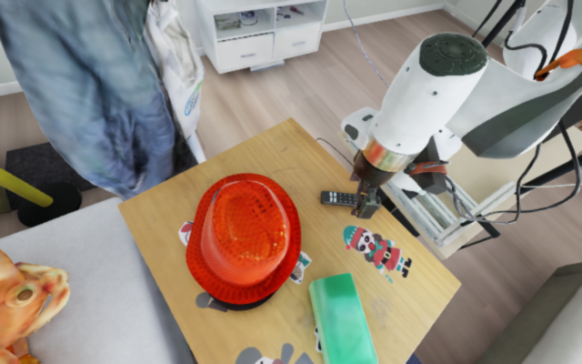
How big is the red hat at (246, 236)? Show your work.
True size ≈ 25.5 cm
Endpoints: (229, 302), (263, 175)
Size in the image = √((263 - 229)² + (302 - 175)²) = 131 px
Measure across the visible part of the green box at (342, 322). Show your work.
True size ≈ 8.5 cm
Endpoints: (317, 328), (364, 317)
Size in the image = √((364 - 317)² + (328 - 317)²) = 48 px
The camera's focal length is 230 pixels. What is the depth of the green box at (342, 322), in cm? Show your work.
Distance = focal length × true size / size in the image = 230 × 8.5 / 48 = 40.7 cm
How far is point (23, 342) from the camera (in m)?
0.75
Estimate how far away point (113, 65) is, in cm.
42.7
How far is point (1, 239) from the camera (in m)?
0.91
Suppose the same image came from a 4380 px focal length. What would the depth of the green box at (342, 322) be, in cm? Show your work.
Distance = focal length × true size / size in the image = 4380 × 8.5 / 48 = 775.6 cm
